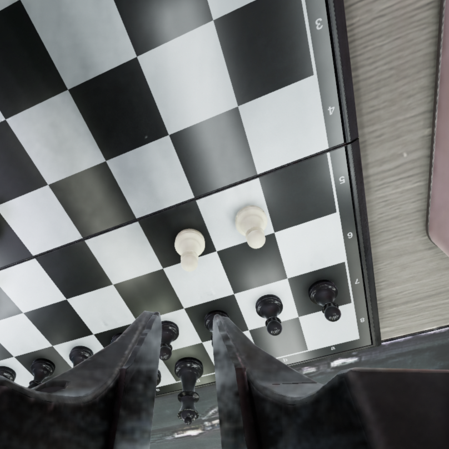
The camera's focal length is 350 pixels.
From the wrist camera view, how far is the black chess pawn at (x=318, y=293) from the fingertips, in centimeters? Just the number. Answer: 9.3
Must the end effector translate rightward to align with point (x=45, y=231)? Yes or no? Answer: no
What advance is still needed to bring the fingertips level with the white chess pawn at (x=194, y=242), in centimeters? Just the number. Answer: 4.8
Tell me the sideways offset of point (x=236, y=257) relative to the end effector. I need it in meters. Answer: 0.026 right
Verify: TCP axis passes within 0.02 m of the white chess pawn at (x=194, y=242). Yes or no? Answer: yes
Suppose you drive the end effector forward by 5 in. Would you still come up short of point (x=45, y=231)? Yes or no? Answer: no
